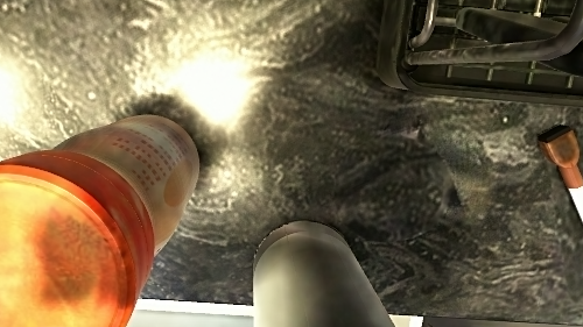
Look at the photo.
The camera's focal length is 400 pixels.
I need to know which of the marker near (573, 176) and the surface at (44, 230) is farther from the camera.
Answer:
The marker near (573, 176)
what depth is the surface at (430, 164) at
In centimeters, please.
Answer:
31 cm
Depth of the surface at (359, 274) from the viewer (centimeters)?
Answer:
24 cm
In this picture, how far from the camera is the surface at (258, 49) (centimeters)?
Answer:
27 cm
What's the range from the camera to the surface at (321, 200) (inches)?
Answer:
12 in
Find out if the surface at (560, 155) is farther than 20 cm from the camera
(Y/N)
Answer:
Y
